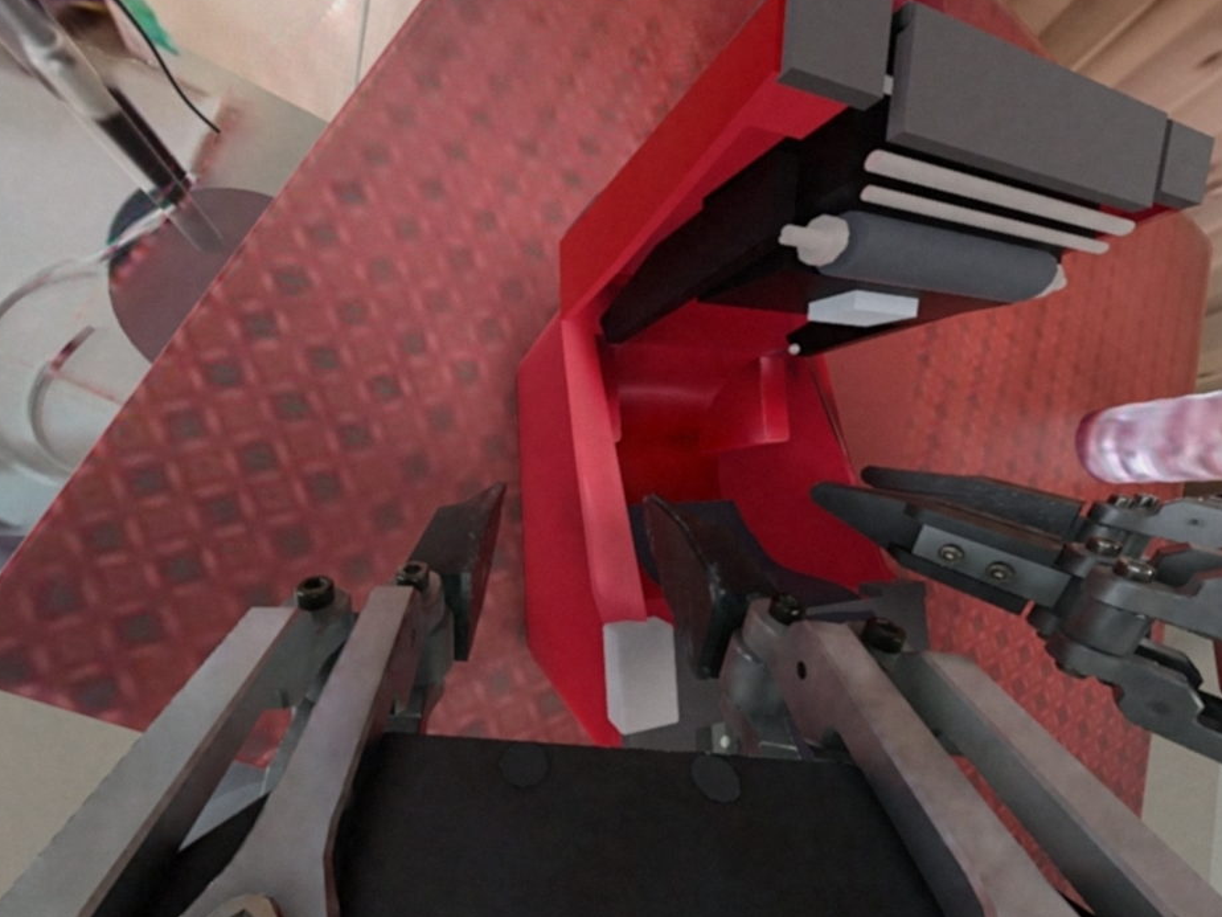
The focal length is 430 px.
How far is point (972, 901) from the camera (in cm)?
3.1
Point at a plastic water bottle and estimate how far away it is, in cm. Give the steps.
Pixel: (1188, 433)
Endpoints: (1151, 400), (1153, 481)
Size in the image = √((1153 − 1151)² + (481 − 400)²) = 81 px
True size ≈ 6.0 cm
Depth = focal length × true size / size in the image = 430 × 6.0 / 81 = 31.9 cm
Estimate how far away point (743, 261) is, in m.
0.086
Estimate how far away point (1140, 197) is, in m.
0.083
